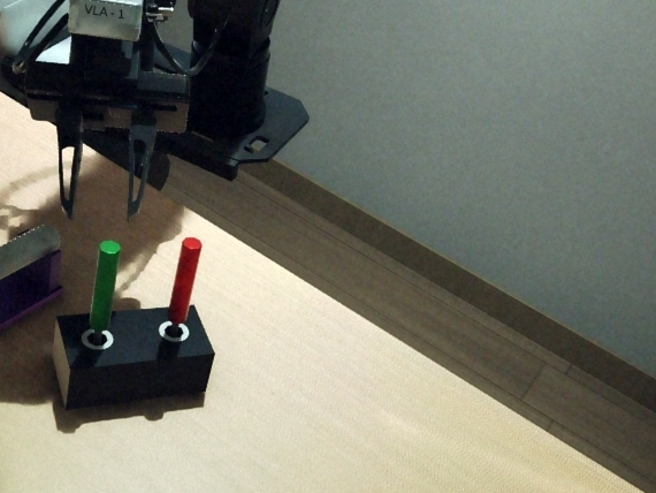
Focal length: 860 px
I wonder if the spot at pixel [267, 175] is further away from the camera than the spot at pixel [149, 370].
yes
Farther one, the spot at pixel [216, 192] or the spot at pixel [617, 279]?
the spot at pixel [216, 192]
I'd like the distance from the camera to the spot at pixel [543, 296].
approx. 196 cm
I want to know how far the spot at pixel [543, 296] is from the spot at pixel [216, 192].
approx. 83 cm
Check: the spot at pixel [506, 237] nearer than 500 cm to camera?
yes
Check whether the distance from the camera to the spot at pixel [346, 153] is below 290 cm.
yes
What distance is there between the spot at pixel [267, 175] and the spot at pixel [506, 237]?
approx. 65 cm
